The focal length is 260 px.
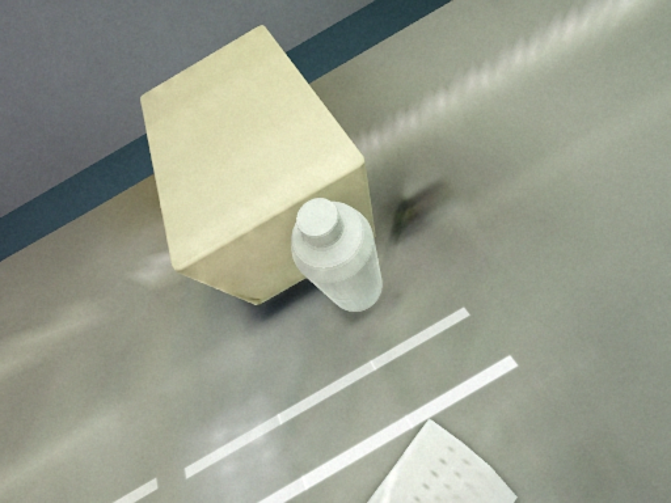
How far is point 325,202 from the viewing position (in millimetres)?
190

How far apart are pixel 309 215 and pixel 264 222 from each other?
0.067m

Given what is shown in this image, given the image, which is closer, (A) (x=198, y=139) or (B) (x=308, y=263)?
(B) (x=308, y=263)

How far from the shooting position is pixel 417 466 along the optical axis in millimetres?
276

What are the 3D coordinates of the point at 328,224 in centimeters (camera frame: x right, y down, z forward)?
(-0.5, -1.9, 18.2)

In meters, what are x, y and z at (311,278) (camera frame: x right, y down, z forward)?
(-0.020, 0.022, 0.218)

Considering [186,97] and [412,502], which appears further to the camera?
[186,97]

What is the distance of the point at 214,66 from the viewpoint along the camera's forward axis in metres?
0.352

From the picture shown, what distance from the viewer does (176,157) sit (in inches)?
11.70

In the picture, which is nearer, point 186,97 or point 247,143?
point 247,143

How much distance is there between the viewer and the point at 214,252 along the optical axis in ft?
0.783

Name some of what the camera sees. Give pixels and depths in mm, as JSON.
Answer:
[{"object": "beige box", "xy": [231, 190], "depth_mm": 258}, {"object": "white bottle", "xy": [329, 270], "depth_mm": 203}]

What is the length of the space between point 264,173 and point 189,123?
14.4cm

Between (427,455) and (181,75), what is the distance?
1.836ft

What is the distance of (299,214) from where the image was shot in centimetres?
19.1

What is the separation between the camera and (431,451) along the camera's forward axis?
27.9cm

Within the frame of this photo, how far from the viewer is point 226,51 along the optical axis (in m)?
0.359

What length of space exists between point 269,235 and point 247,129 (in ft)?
0.414
